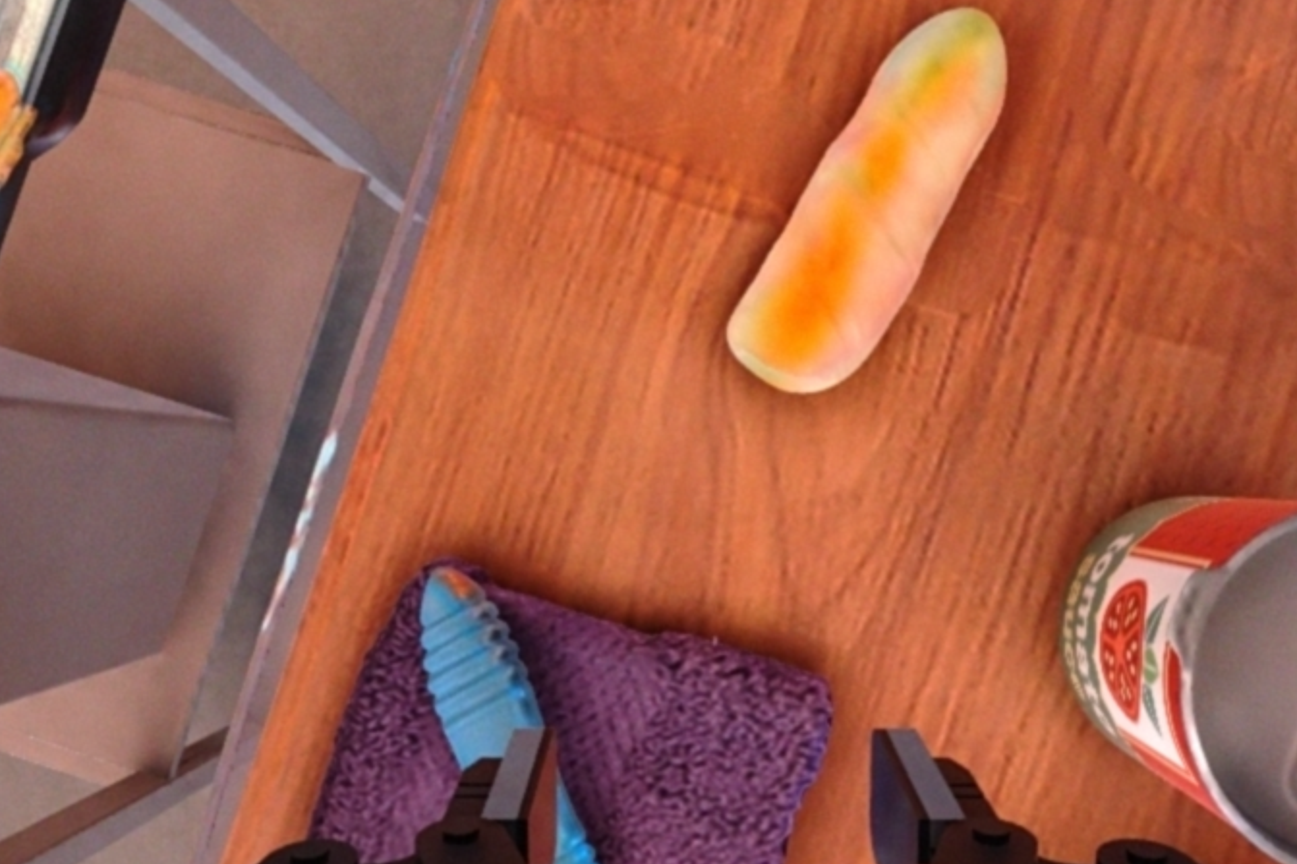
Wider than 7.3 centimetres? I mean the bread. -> No.
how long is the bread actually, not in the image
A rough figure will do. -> Around 10 centimetres long.
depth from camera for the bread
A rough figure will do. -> Roughly 27 centimetres.
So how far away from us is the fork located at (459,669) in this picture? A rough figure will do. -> I'd estimate 27 centimetres.
